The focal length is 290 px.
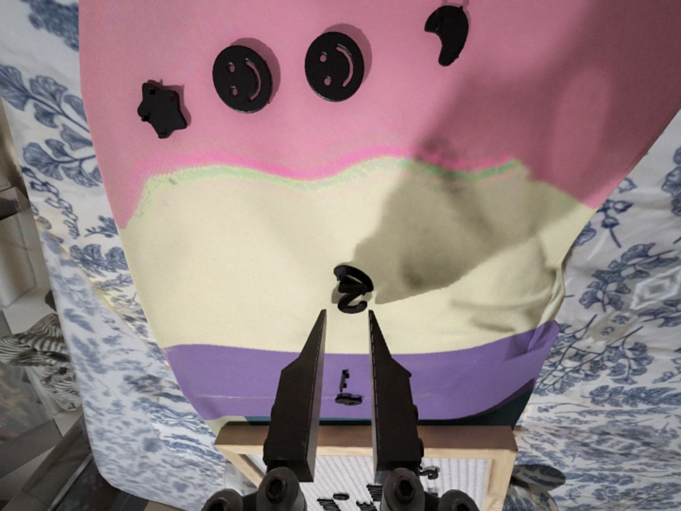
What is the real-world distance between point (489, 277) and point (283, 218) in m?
0.095

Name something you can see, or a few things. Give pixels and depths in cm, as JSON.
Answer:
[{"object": "black moon", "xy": [454, 20], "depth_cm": 8.8}, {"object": "black star", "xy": [158, 112], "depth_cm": 10.3}, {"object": "black character", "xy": [361, 289], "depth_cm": 12.1}, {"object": "black smiley", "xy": [220, 77], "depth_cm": 9.4}]

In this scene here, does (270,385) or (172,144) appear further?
(270,385)

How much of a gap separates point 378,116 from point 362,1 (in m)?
0.032

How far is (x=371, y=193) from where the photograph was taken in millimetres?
110

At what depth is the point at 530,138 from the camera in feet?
0.346

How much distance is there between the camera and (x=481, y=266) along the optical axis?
125 mm

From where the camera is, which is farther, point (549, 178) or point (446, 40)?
point (549, 178)

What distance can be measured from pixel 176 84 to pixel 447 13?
3.53 inches

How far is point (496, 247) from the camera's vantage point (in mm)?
122

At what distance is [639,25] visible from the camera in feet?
0.317

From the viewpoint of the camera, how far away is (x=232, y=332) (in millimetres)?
158

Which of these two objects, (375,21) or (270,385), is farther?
(270,385)

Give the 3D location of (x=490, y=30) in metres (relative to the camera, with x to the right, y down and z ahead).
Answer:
(0.049, -0.073, 0.091)

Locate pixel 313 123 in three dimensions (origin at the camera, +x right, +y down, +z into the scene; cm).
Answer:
(-0.9, -4.6, 10.2)

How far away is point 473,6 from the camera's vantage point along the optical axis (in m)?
0.088

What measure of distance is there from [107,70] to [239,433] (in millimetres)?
255

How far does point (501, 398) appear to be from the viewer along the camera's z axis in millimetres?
204
